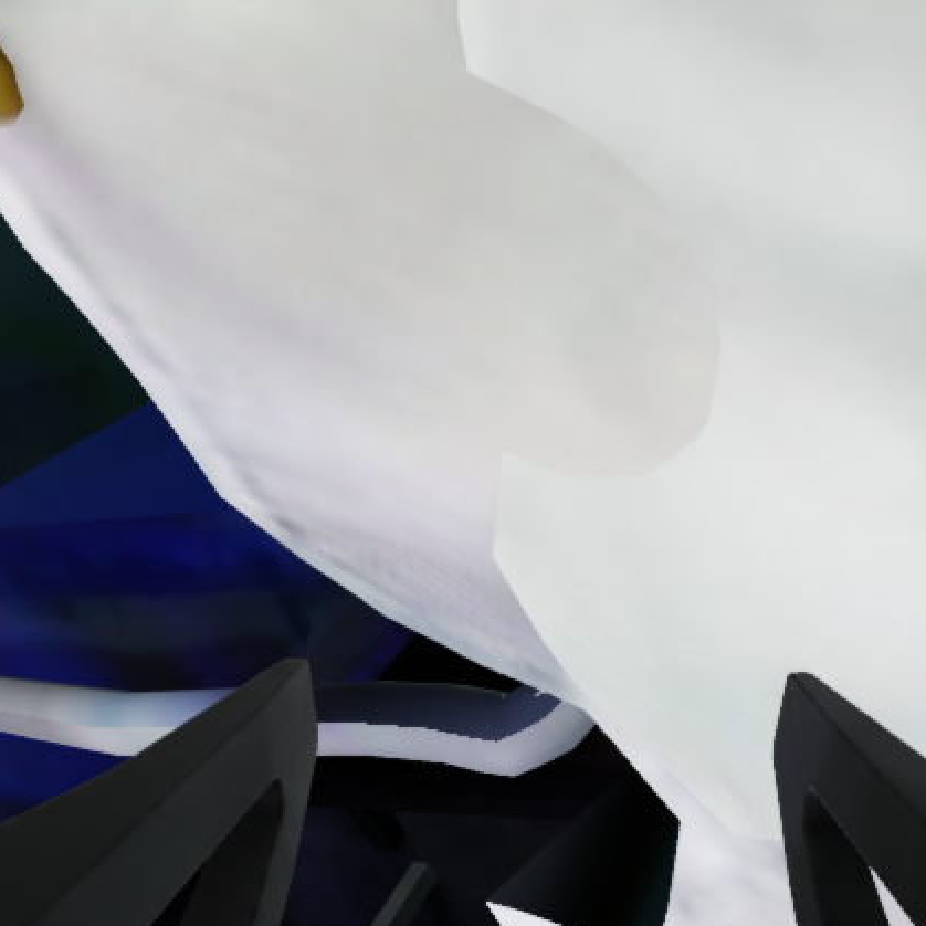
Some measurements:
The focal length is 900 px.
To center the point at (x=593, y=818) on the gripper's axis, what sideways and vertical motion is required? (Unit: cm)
Right 0.8 cm, down 14.5 cm.
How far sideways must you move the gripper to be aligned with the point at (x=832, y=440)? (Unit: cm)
Right 4.2 cm.
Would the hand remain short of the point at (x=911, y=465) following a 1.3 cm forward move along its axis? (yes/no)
Yes.
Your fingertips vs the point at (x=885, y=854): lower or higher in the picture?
Higher.
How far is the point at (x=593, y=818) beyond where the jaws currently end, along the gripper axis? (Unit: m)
0.110 m.
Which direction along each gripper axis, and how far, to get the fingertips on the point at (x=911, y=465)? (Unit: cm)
Right 5.3 cm, up 1.8 cm, forward 3.0 cm.
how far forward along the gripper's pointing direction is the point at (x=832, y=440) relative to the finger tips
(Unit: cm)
3.5 cm.
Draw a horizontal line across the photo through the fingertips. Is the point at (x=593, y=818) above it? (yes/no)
No.
